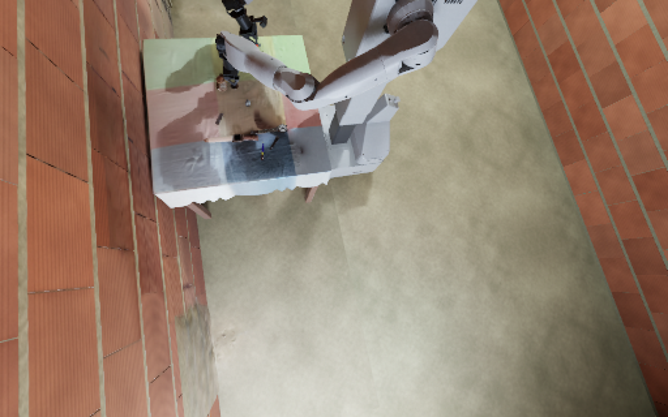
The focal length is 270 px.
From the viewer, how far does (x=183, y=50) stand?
4.474 feet

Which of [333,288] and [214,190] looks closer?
[214,190]

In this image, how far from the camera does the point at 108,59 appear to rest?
103.3 cm

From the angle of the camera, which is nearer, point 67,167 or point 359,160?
point 67,167

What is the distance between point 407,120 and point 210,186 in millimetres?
1835

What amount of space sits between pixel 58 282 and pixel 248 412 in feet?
5.132

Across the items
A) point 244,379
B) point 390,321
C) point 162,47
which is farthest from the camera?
point 390,321

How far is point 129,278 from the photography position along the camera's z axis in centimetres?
91.5

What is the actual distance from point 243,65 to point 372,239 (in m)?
1.476

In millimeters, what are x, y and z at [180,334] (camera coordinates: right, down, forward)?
(-704, 578, 1250)

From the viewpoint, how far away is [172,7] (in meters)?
2.220

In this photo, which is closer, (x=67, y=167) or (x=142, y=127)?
(x=67, y=167)

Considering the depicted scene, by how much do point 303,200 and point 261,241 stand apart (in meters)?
0.435

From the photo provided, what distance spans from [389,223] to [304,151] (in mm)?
1079

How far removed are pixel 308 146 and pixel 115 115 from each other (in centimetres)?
77.7

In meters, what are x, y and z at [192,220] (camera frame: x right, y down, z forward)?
(-0.926, 0.081, 1.782)

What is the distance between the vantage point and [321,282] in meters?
1.973

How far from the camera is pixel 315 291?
1.950 meters

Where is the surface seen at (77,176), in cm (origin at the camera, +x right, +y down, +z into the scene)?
(-69.9, -8.7, 74.3)

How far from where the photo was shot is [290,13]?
7.983 feet

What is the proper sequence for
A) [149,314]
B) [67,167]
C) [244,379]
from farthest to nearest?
[244,379]
[149,314]
[67,167]

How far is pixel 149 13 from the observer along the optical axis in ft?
5.346

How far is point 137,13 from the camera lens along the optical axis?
4.688 feet
